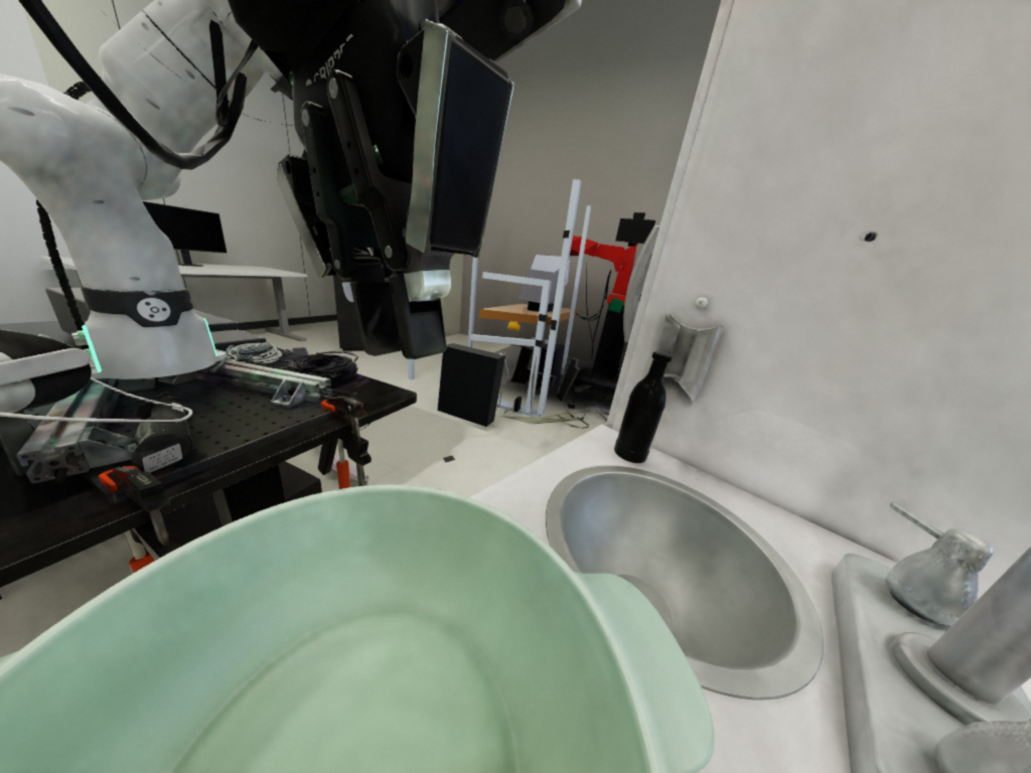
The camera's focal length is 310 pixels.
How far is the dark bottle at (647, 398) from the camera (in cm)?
29.1
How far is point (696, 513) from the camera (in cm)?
26.0
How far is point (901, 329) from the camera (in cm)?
20.5
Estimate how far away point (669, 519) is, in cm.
27.1
